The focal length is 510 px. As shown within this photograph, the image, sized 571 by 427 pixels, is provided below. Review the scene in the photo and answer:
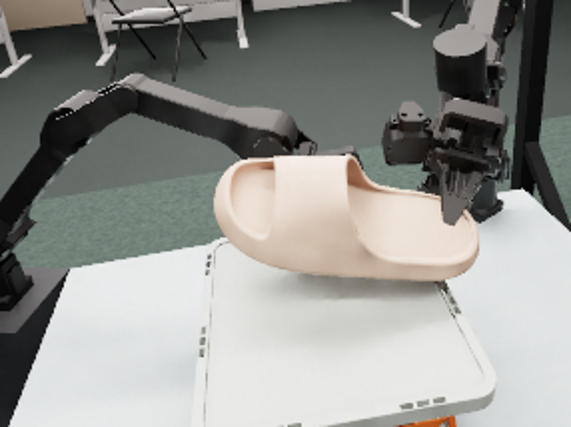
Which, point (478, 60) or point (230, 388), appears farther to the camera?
point (478, 60)

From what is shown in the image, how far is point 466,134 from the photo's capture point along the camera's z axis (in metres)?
0.50

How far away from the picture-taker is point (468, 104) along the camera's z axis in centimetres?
48.5

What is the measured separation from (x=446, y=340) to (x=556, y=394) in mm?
238

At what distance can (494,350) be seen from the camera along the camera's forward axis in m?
0.67

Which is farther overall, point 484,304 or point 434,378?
point 484,304

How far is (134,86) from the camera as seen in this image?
0.62 metres

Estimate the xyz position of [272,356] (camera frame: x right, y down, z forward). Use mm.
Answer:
(-9, 119, 482)

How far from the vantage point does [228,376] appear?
18.54 inches

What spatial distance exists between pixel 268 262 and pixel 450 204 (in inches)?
7.44

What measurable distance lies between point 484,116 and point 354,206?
0.15 metres

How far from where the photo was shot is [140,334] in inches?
30.43

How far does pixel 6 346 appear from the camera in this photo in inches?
32.55

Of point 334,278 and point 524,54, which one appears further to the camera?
point 524,54

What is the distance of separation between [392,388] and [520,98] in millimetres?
1539

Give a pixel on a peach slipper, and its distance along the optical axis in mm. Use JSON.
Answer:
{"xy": [334, 222], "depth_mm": 458}

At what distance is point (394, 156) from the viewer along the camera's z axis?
581 mm

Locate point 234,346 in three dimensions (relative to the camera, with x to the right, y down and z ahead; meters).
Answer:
(-0.043, 0.113, 0.497)
